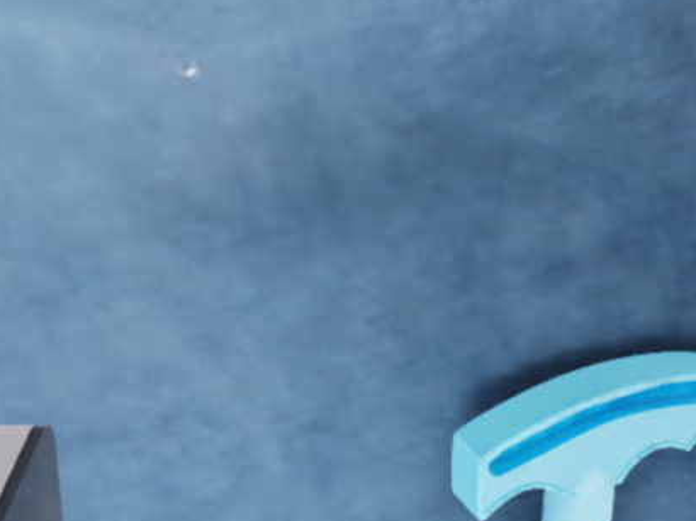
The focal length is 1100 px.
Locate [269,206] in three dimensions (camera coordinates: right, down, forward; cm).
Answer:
(-1.6, -1.1, 22.8)

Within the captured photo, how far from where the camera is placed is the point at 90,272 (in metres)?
0.225

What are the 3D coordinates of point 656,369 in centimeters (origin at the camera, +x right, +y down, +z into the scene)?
(6.9, 2.4, 24.8)

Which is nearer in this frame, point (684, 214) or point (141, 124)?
point (141, 124)

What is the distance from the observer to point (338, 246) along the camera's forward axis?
235 mm

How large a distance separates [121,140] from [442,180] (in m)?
0.068

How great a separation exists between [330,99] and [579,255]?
0.226ft

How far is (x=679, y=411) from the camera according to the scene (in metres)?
0.251

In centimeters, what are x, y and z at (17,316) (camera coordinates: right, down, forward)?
(-6.8, 1.2, 22.6)

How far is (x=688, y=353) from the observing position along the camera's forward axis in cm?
25.9

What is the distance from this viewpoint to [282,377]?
0.244m

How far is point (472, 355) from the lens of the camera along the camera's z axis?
0.252 meters

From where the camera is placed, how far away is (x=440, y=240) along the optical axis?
0.786 ft

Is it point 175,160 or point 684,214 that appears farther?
point 684,214

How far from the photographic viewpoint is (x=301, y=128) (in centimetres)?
22.3

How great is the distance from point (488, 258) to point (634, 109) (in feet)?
0.147

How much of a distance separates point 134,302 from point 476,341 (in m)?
0.077

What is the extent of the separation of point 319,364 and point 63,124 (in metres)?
0.077

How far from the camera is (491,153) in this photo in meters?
0.234
